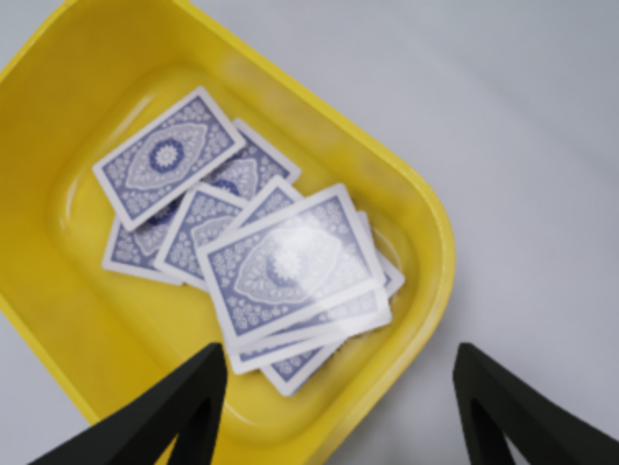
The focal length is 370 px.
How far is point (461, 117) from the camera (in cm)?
20.5
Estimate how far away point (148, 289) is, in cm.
22.0
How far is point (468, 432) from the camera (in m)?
0.10
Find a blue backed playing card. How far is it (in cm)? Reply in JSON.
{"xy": [293, 271], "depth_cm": 18.8}
